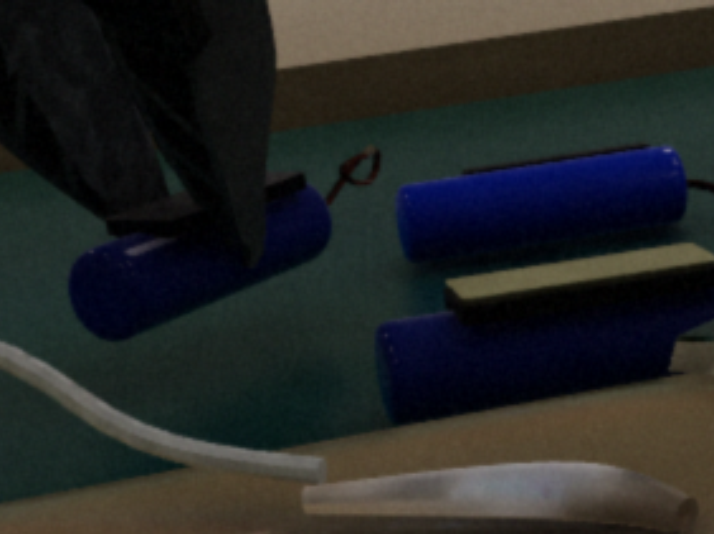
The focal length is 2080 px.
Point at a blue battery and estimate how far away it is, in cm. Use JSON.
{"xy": [568, 186], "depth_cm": 46.1}
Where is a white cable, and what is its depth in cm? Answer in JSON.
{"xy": [624, 494], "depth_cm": 22.4}
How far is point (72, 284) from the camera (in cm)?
37.9
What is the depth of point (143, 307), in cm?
37.3
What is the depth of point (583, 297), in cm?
33.9
